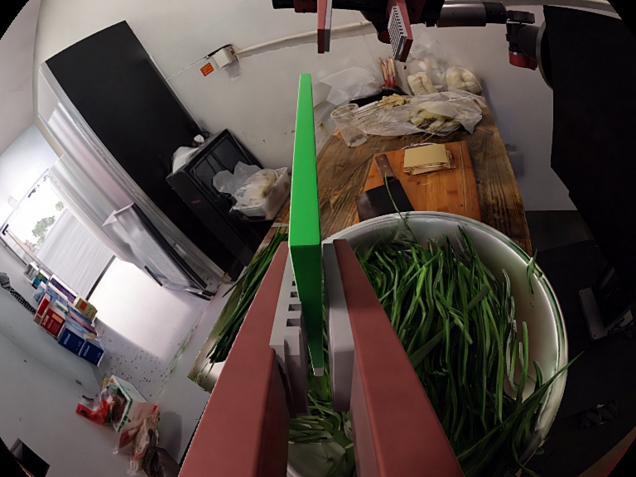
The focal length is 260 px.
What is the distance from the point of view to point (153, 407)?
3.342 ft

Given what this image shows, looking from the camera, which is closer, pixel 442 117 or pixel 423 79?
pixel 442 117

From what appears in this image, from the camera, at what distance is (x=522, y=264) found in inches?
8.93

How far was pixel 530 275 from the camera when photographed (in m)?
0.214

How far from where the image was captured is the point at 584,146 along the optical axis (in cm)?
21.2

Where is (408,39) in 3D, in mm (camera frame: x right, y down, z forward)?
(50, -111, 107)

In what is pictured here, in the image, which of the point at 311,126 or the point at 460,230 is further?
the point at 460,230

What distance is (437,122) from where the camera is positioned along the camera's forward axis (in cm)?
63.9

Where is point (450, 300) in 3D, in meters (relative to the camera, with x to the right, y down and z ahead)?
(0.158, 0.073, 0.273)

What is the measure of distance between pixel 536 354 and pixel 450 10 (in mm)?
616

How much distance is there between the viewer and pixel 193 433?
1052mm

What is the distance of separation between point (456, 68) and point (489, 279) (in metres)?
0.848

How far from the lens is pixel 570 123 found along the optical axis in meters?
0.231

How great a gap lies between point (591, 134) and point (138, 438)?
1.959 m

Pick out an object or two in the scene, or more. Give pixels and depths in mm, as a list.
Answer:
- crumpled translucent bag (341, 91): 878 mm
- clear food bag (419, 46): 691 mm
- clear plastic cup (351, 130): 766 mm
- green card (304, 221): 33 mm

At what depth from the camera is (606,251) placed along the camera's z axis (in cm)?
19.9

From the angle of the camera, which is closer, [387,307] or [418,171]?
[387,307]

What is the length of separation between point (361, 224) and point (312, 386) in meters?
0.247
